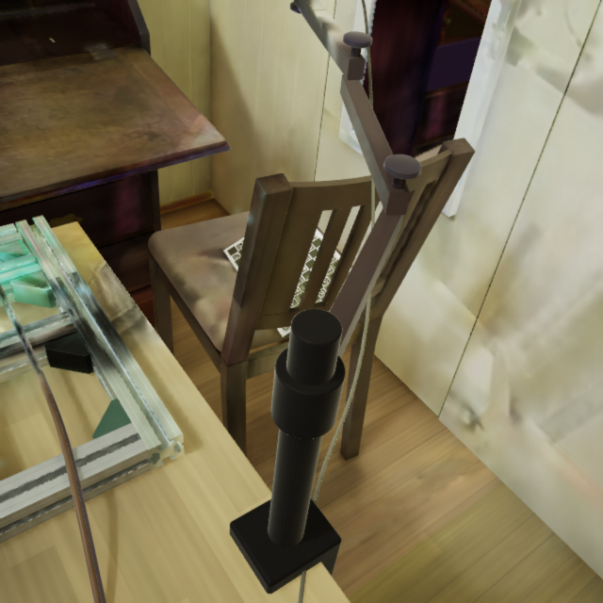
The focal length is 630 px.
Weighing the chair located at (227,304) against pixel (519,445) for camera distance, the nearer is the chair located at (227,304).
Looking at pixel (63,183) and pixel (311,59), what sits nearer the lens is pixel (63,183).
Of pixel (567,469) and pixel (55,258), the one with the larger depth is pixel (567,469).
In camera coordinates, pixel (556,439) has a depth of 1.33m.
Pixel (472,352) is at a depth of 1.45m.
